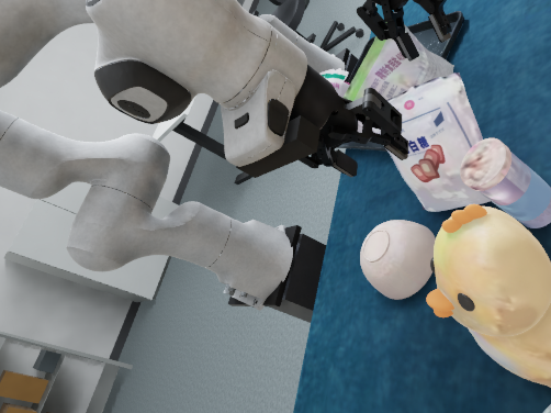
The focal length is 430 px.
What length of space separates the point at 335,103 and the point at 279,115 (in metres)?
0.078

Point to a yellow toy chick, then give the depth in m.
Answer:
(539, 339), 0.333 m

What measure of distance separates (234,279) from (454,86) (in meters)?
0.546

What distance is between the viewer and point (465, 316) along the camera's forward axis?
0.344 metres

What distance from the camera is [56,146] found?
70.3 cm

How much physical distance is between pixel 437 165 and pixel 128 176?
0.498 meters

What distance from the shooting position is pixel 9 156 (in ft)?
2.190

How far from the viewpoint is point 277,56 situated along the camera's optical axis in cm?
37.7

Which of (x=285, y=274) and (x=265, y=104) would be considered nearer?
(x=265, y=104)

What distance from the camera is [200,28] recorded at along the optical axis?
13.36 inches

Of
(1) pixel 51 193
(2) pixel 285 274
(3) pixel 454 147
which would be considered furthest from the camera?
(2) pixel 285 274

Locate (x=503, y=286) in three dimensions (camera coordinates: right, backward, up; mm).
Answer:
(167, -309, -58)

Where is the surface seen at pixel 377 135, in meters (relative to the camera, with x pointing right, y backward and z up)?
(0.110, -0.456, 0.076)

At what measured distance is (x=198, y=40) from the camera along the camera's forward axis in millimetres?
343

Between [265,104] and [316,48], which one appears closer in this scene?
[265,104]

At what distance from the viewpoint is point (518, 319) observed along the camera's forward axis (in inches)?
12.49

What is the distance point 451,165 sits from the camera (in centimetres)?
52.1

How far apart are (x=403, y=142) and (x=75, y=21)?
0.404m
